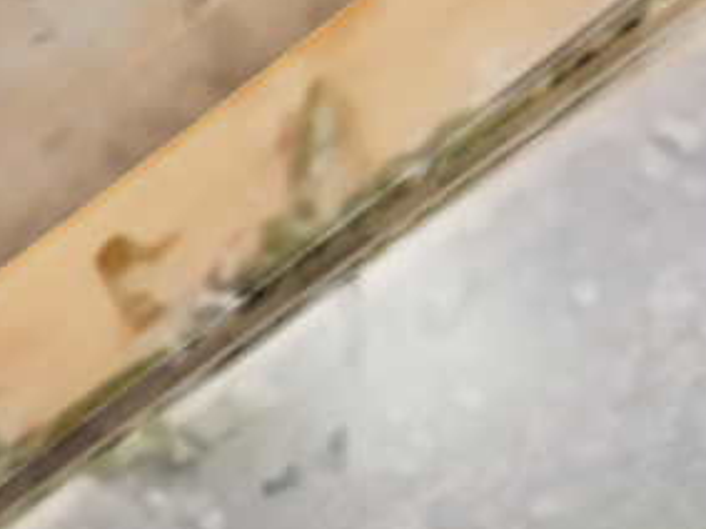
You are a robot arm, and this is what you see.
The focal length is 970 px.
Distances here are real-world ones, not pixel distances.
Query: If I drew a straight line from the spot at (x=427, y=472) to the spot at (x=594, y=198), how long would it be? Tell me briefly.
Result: Best guess: 63 millimetres.
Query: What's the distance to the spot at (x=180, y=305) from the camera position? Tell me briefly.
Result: It's 210 millimetres away.
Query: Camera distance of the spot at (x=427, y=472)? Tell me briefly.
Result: 194 millimetres from the camera.
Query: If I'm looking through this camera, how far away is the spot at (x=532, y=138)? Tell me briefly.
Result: It's roughly 205 millimetres from the lens.
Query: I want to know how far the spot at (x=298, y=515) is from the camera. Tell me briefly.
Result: It's roughly 189 millimetres from the lens.
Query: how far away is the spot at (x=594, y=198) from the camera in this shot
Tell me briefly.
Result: Around 202 millimetres.
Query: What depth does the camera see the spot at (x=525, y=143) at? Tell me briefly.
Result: 204 millimetres.
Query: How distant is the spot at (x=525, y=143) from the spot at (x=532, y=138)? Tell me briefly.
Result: Estimated: 2 millimetres.
